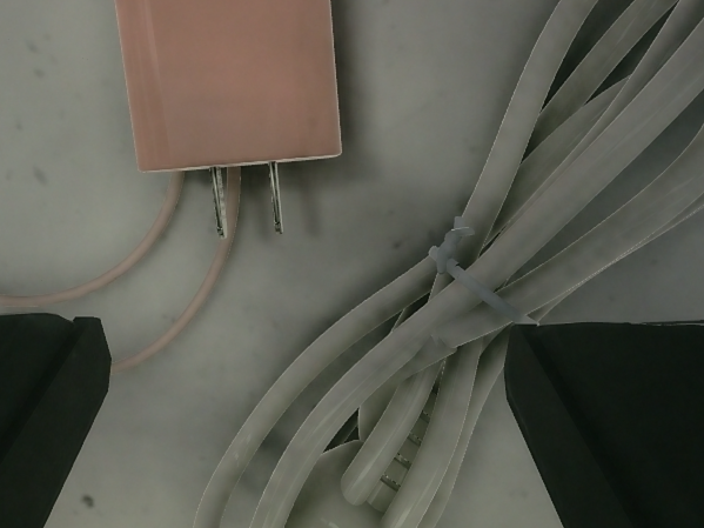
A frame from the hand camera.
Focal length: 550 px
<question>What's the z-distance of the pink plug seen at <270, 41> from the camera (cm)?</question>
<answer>10.4</answer>
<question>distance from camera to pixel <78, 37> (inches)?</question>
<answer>5.3</answer>
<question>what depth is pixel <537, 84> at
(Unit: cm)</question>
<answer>11.2</answer>
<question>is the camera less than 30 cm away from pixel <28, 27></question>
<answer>Yes</answer>
